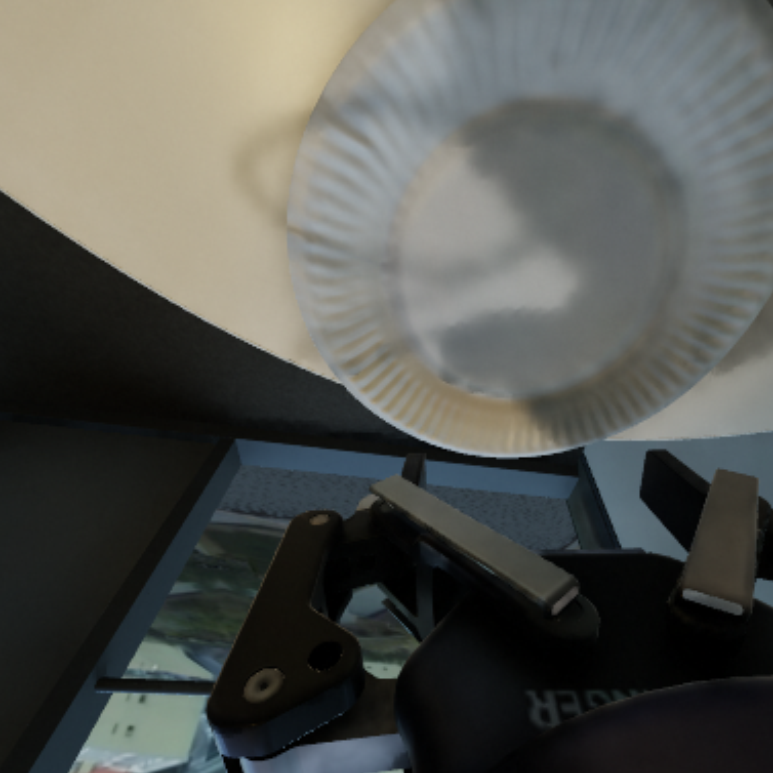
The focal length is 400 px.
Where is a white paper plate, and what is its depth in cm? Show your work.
Location: (558, 152)
Opposite edges: (379, 16), (721, 358)
Size in the image = √((721 − 379)² + (358 − 16)²) = 484 px
Actual size ≈ 21.2 cm
Depth = focal length × actual size ÷ size in the image = 400 × 21.2 ÷ 484 = 17.5 cm
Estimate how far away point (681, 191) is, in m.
0.18
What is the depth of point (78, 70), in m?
0.16
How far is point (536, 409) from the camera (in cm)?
25.8
